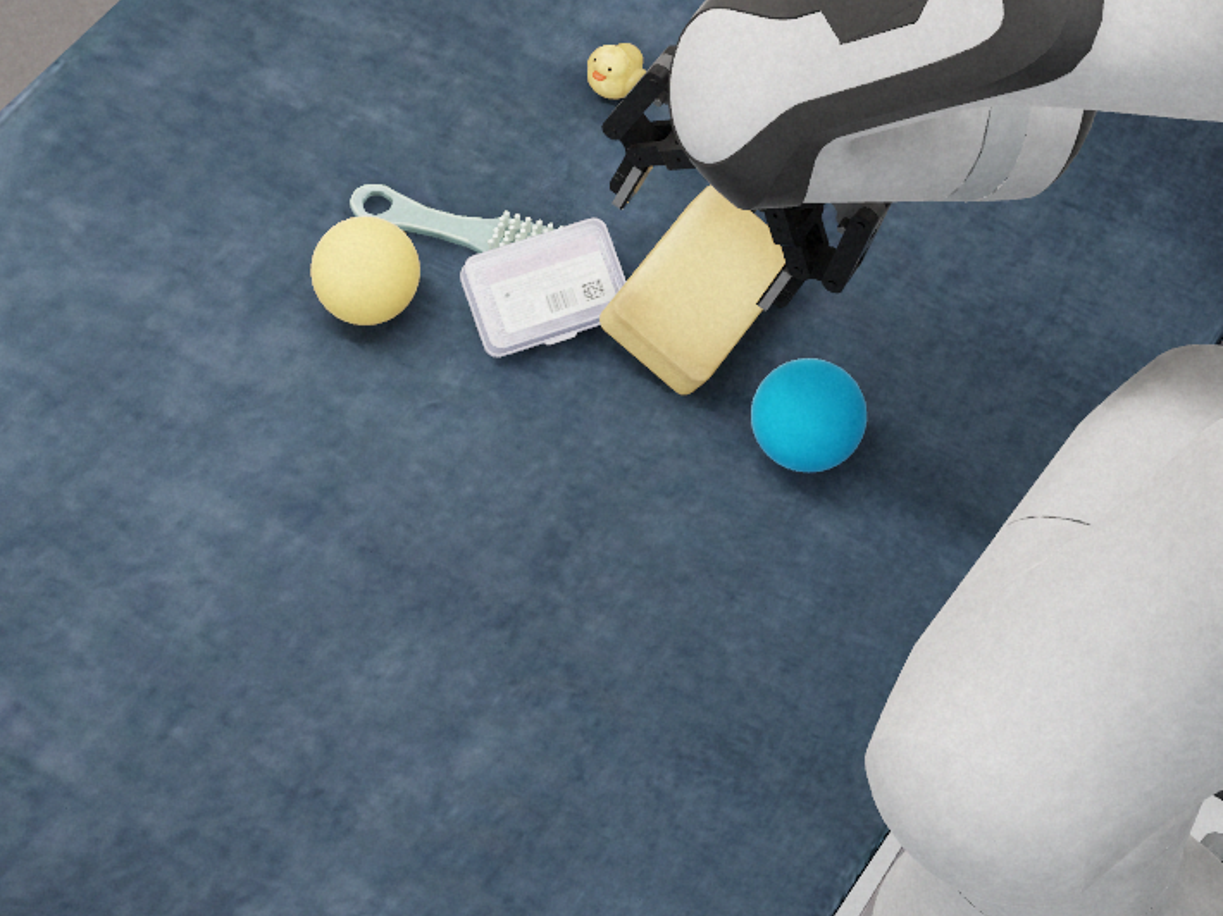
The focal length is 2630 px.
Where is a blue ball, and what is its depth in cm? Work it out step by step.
Position in the image: (810, 431)
Edges: (751, 414), (866, 414)
Apparent span = 866 - 751 = 115 px
Physical span ~ 6.3 cm
Depth = focal length * physical span / apparent span = 2630 * 6.3 / 115 = 144.1 cm
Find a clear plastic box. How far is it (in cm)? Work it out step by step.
Position in the image: (509, 293)
Edges: (472, 313), (619, 264)
Apparent span = sqrt((619 - 472)**2 + (313 - 264)**2) = 155 px
Physical span ~ 9.1 cm
Depth = focal length * physical span / apparent span = 2630 * 9.1 / 155 = 154.4 cm
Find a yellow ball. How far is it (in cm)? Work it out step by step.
Position in the image: (374, 252)
Edges: (312, 271), (419, 271)
Apparent span = 419 - 312 = 107 px
Physical span ~ 6.3 cm
Depth = focal length * physical span / apparent span = 2630 * 6.3 / 107 = 154.9 cm
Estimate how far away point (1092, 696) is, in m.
0.931
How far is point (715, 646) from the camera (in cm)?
143.1
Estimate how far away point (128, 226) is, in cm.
163.8
